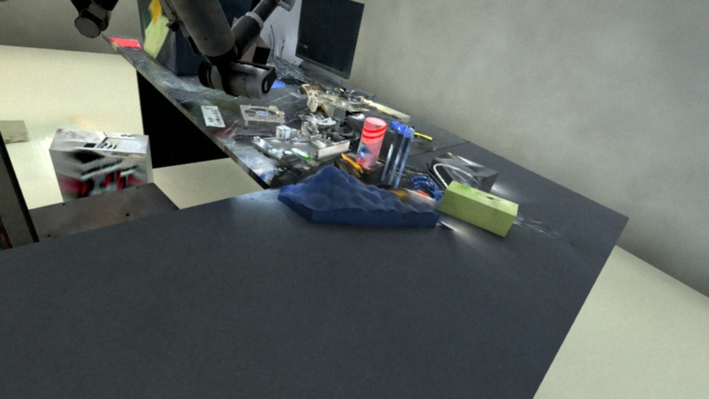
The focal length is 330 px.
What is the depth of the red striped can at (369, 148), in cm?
80.1
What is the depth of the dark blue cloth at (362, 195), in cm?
72.6
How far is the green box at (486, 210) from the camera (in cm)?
72.7
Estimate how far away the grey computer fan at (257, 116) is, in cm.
99.0
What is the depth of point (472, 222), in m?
0.776
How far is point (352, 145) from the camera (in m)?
1.027
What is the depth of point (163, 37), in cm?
122.0
